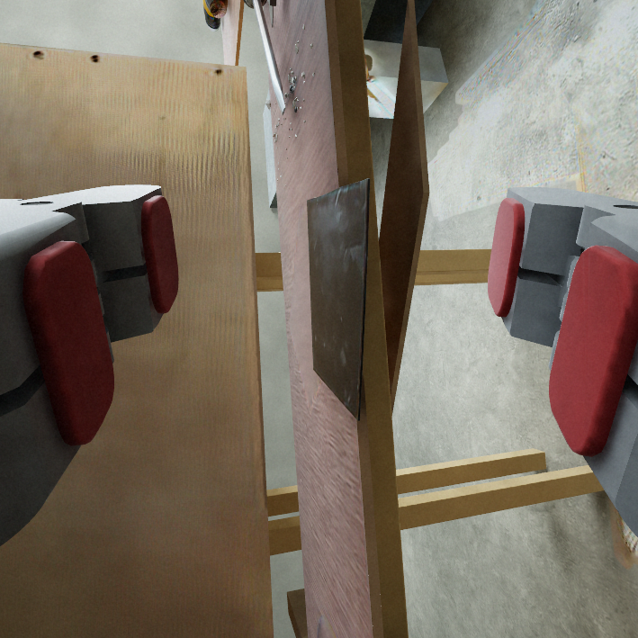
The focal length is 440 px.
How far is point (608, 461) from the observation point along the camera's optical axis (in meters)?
0.062

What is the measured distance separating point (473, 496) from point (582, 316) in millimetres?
930

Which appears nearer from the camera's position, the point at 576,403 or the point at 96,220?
the point at 576,403

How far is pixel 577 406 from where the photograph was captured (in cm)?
6.8

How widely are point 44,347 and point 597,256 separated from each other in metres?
0.080

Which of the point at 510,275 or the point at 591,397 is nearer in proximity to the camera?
the point at 591,397

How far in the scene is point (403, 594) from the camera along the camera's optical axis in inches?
10.92

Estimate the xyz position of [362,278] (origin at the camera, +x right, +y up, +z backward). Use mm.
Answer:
(17, 16, -174)

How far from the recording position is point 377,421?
0.281 m

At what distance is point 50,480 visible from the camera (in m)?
0.063

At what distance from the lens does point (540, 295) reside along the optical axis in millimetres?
107

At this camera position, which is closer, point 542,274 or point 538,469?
point 542,274

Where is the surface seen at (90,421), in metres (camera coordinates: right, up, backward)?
(-0.037, -0.017, -0.072)

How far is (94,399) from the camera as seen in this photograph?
0.243ft

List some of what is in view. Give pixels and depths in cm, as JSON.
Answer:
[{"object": "thin dark rectangular plate", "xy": [338, 361], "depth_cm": 21.2}]

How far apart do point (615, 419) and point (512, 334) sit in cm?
5.6

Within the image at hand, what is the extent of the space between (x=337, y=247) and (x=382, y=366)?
0.355ft

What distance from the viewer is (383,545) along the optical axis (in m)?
0.276
